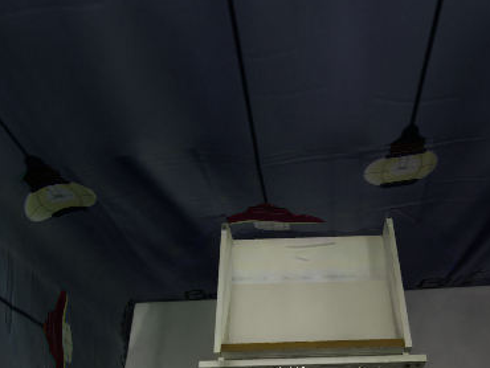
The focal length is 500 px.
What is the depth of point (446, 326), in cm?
124.4
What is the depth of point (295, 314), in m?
0.944
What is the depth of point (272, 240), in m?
1.032
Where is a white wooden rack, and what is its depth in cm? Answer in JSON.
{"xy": [359, 302], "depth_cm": 94.5}
